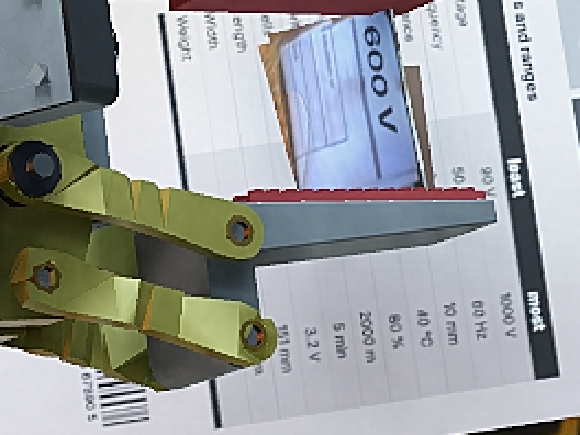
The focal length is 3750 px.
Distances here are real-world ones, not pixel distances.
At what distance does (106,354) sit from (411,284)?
0.11 m

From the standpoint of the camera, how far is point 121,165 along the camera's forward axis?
81.1 centimetres

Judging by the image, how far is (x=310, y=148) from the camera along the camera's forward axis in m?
0.78

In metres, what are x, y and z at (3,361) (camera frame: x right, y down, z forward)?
(-0.061, 0.031, 0.808)

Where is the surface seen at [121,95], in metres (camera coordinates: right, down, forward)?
(-0.036, -0.026, 0.813)

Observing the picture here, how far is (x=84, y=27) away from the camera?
0.65 metres

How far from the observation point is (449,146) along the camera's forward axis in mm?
809

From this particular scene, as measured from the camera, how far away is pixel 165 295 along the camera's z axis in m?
0.69

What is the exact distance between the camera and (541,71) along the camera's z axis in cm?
81.2

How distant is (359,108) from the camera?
766mm

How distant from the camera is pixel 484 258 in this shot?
31.67 inches

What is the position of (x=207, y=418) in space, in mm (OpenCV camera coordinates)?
(-18, 43, 804)

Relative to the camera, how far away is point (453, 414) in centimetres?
79.9
